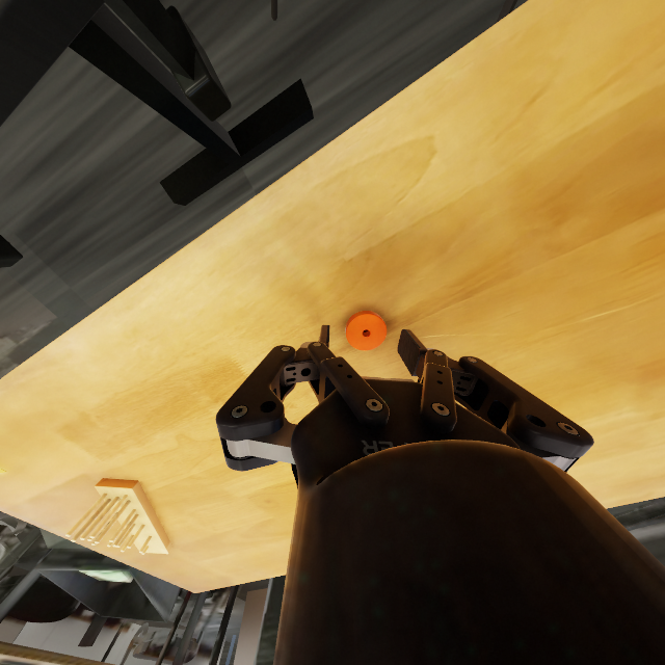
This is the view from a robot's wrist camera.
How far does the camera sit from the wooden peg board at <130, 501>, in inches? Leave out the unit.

11.4

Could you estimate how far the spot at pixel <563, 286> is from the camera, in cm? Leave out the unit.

16.5

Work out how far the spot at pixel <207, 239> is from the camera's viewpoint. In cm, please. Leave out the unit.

15.2

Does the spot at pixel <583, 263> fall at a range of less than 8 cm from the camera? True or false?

False

